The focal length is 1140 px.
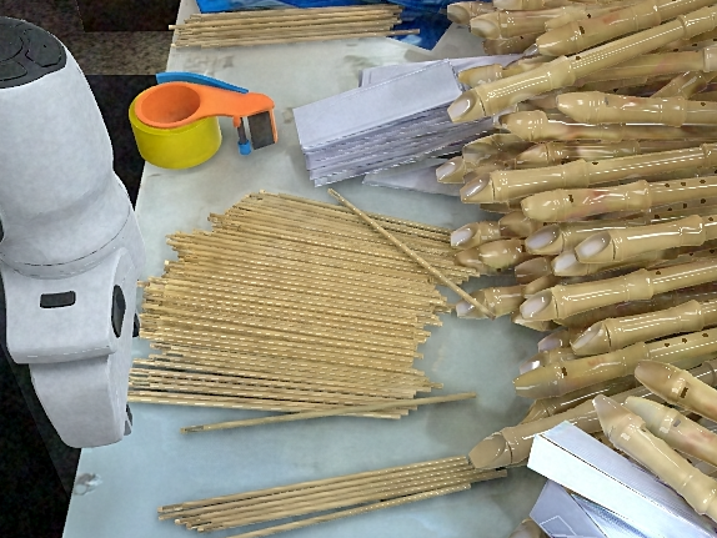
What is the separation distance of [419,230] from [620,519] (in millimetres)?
470

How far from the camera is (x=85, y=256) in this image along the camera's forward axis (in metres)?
0.717

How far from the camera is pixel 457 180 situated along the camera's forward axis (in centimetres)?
125.5

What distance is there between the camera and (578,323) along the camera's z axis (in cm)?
110.6

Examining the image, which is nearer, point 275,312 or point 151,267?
point 275,312

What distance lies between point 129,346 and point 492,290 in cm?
45.5

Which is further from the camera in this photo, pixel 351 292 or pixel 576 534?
pixel 351 292

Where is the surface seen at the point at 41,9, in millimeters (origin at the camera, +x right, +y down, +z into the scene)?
(-712, -585, 2686)

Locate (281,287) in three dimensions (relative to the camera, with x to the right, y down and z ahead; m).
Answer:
(-0.078, 0.020, 1.181)

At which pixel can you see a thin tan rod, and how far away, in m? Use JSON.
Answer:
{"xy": [237, 386], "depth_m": 1.114}

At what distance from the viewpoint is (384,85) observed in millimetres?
1287

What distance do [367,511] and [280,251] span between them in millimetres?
328

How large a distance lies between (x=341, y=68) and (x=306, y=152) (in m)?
0.213

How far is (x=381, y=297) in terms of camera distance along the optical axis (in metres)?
1.166

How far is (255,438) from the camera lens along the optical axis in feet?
3.537

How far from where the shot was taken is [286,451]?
3.499 ft

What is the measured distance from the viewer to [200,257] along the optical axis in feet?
3.990
